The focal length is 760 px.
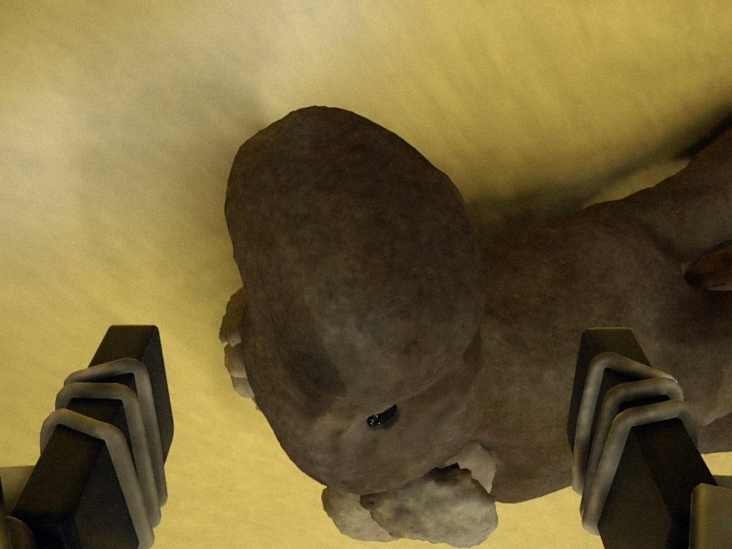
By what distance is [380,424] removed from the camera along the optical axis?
0.418ft

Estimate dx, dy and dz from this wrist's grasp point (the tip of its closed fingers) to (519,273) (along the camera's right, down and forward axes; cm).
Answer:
(3.4, -1.4, 4.6)

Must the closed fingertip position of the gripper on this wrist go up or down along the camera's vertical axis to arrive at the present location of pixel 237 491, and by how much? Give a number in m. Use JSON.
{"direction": "down", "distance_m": 0.064}

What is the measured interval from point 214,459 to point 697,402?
0.153 metres

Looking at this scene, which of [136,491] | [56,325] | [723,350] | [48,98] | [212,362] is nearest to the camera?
[136,491]

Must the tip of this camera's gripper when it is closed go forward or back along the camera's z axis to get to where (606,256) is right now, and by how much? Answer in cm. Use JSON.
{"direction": "forward", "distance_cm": 5.3}

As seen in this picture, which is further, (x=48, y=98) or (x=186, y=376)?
(x=186, y=376)

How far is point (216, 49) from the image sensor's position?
157mm

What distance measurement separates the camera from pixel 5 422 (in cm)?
21.2

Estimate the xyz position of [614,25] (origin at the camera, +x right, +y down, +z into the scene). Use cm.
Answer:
(6.0, -6.0, 18.4)

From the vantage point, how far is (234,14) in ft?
0.501

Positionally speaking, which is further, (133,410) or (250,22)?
(250,22)

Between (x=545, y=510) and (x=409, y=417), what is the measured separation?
26.8cm

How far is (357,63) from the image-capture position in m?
0.169

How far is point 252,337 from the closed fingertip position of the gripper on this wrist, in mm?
21

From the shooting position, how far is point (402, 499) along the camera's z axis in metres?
0.142

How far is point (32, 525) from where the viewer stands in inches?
3.15

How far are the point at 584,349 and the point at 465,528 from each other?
55 mm

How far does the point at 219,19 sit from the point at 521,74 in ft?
0.245

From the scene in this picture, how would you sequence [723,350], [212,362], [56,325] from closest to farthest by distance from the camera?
[723,350]
[56,325]
[212,362]

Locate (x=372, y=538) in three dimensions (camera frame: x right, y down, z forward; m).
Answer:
(0.002, 0.067, 0.195)

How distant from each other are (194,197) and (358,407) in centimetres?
8.8

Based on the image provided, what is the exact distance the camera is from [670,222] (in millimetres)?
192

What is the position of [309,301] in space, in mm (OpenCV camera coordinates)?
(-7, 4, 100)

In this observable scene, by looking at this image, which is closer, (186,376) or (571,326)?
(571,326)

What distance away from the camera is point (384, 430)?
12.9cm

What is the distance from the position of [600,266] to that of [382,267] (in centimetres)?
9.1
